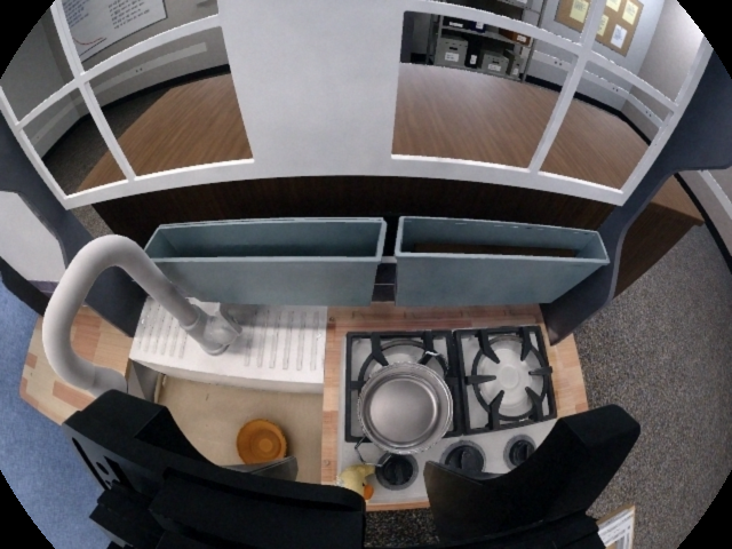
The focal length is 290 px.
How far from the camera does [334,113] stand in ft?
0.545

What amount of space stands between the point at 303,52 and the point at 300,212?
32.5 cm

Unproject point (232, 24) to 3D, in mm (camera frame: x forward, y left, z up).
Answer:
(106, 76, 143)

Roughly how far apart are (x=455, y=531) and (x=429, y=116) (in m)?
0.497

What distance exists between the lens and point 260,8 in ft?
0.330

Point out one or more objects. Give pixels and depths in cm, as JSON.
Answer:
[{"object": "silver metal pot", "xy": [398, 406], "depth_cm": 29.0}, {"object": "stove knob", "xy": [397, 475], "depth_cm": 24.9}, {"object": "tap spout", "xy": [113, 246], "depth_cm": 16.1}, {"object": "tap lever", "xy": [220, 332], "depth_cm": 30.6}]

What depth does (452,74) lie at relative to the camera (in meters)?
0.554

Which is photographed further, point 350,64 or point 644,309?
point 644,309

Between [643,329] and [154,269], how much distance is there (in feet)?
5.647

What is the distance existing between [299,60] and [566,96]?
18.0 centimetres

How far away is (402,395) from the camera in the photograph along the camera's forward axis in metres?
0.298

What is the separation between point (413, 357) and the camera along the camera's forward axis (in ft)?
1.119

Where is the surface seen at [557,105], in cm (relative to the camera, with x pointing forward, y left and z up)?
(14.8, -13.8, 12.1)

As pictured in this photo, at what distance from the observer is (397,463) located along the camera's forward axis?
256 mm

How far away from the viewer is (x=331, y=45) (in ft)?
0.412

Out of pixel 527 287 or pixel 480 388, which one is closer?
pixel 527 287

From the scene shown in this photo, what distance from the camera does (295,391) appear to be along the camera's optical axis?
41.1 cm

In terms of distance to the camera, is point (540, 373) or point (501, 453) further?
point (540, 373)
